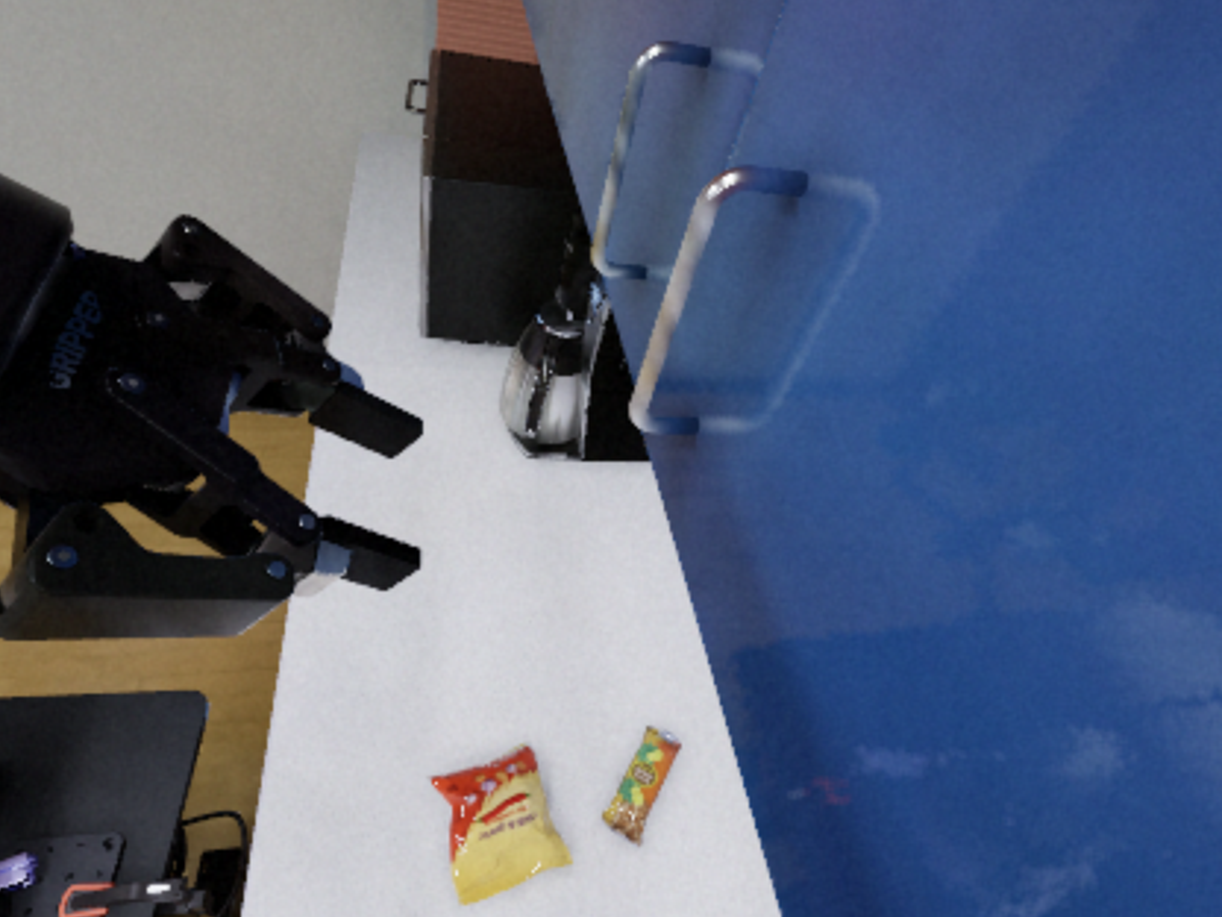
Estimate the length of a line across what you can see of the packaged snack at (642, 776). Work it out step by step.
Physical span ≈ 12.0 cm
Opposite edges: (619, 835), (660, 731)
Span in the image = √((660 − 619)² + (835 − 731)²) = 112 px
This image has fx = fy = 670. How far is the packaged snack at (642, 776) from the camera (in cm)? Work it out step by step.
Distance from the camera = focal length × physical span / span in the image = 670 × 12.0 / 112 = 71.8 cm
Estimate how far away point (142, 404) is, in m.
0.172
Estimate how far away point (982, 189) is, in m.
0.134
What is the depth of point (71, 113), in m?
1.548
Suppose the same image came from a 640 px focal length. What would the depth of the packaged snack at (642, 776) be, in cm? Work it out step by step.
Distance from the camera = focal length × physical span / span in the image = 640 × 12.0 / 112 = 68.6 cm
